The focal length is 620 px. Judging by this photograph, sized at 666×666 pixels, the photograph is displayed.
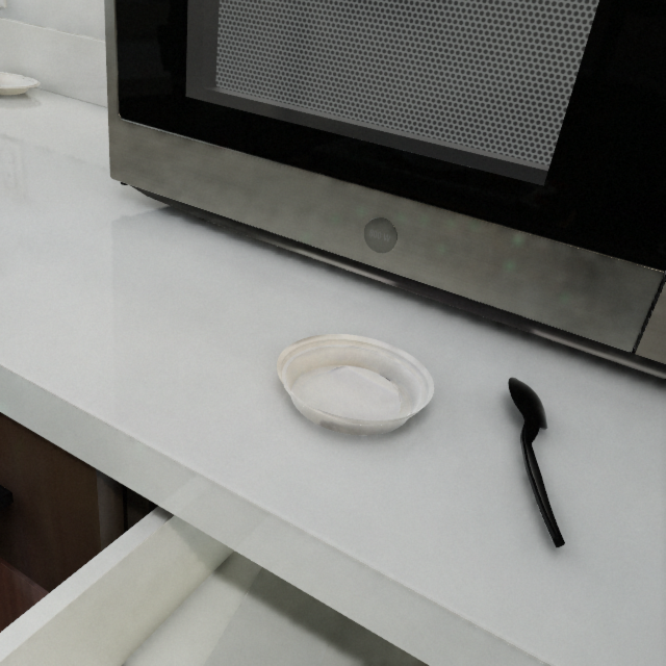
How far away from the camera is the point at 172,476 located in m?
0.312

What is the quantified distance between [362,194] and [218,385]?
20.9 cm

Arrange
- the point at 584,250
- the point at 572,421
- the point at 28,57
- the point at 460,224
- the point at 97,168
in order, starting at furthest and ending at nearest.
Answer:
the point at 28,57, the point at 97,168, the point at 460,224, the point at 584,250, the point at 572,421

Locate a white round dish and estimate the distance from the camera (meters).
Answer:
[358, 373], 0.392 meters

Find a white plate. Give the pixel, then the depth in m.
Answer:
(23, 83), 1.083 m

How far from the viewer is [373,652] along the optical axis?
39.3 centimetres

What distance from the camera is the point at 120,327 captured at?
412mm

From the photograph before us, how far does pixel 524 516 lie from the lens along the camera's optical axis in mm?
306

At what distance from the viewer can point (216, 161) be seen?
0.551m

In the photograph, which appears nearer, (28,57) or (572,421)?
(572,421)

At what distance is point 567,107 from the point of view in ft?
1.313

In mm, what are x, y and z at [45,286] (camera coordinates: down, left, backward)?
(-33, 208, -448)

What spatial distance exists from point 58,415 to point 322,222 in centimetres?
26.6

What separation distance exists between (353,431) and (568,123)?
246mm

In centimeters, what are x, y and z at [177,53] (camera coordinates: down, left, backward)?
(-24.0, 13.4, -53.3)

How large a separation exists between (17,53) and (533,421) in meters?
1.149

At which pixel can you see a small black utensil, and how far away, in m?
(527, 398), 0.368 m

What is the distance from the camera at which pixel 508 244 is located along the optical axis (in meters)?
0.449

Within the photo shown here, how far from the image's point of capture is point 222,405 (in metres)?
0.351
